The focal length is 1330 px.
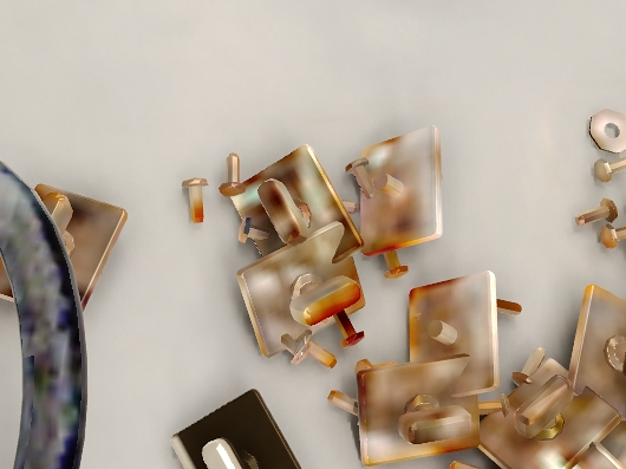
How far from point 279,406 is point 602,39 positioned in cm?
12.2

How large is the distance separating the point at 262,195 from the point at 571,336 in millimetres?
76

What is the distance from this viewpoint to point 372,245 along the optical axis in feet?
0.912

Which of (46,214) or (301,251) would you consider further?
(301,251)

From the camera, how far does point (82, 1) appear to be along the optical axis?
28.6 centimetres

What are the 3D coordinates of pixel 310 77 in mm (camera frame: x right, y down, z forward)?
(-1, -35, 294)

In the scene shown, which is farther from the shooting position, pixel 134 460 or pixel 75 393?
pixel 134 460

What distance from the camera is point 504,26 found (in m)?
0.311

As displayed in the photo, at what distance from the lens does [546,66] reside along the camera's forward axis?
1.019 feet

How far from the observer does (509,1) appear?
1.031 ft

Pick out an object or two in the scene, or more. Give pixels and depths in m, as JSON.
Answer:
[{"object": "gold clasp", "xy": [282, 286], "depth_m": 0.264}, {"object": "dark turn lock clasp", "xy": [246, 463], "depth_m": 0.249}]

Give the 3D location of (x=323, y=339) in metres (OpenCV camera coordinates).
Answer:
(0.002, 0.022, 0.273)

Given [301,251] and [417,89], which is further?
[417,89]

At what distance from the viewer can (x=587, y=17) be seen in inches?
12.54

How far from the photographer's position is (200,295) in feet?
0.885

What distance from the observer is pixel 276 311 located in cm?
26.5

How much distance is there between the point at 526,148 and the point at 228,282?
0.254 ft

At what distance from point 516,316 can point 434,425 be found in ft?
0.142
